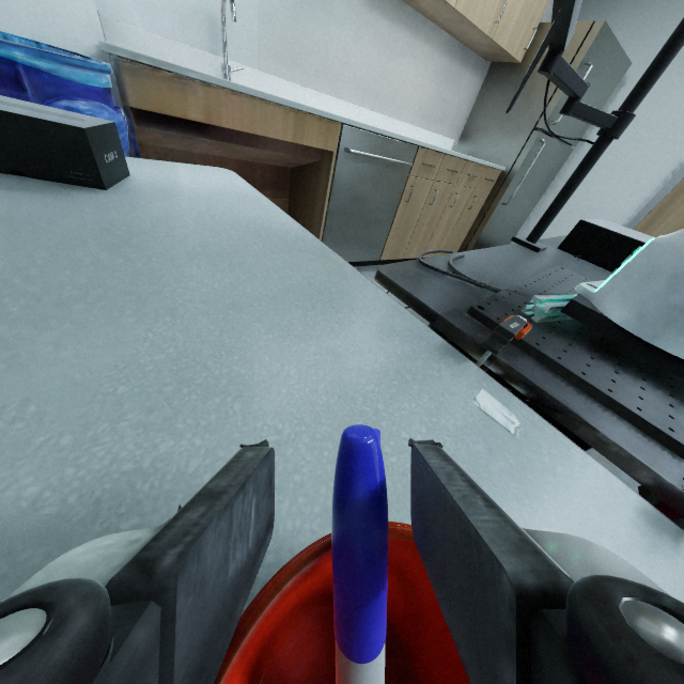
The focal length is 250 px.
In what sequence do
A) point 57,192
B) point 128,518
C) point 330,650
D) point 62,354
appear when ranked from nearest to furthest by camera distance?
1. point 330,650
2. point 128,518
3. point 62,354
4. point 57,192

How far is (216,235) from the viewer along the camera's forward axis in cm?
36.0

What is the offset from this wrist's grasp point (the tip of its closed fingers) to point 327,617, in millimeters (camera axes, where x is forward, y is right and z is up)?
(42, -6, -81)

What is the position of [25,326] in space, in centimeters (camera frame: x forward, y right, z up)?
(18.6, -23.6, 1.2)

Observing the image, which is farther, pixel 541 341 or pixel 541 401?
pixel 541 341

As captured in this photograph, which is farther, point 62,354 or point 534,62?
point 62,354

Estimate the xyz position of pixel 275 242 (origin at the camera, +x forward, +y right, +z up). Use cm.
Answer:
(38.8, -10.4, 15.6)

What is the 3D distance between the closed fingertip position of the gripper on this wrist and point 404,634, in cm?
9.6

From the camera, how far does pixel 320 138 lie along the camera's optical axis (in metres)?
1.30

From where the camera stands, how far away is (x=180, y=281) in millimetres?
265

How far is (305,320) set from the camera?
0.870ft

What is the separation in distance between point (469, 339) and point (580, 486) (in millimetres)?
159

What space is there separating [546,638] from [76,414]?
22.1cm

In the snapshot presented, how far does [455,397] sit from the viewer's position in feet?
0.76

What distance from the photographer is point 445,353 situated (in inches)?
10.93

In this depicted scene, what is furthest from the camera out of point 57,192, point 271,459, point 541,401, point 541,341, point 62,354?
point 57,192

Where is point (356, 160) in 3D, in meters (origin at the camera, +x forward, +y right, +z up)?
(1.474, 0.085, 1.070)

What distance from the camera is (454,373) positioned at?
0.841 feet

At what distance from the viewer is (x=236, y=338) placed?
0.737 ft

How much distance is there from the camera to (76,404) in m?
0.15

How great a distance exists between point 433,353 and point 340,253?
1737 millimetres

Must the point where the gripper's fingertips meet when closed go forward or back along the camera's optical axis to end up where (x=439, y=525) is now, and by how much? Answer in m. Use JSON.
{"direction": "back", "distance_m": 0.018}

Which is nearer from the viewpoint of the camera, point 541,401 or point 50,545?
point 50,545

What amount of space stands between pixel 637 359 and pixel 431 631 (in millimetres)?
429

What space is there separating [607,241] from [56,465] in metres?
1.13

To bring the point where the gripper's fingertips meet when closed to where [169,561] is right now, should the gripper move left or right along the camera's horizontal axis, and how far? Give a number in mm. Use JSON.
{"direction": "left", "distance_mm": 19}

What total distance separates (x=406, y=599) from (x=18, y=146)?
0.63 meters
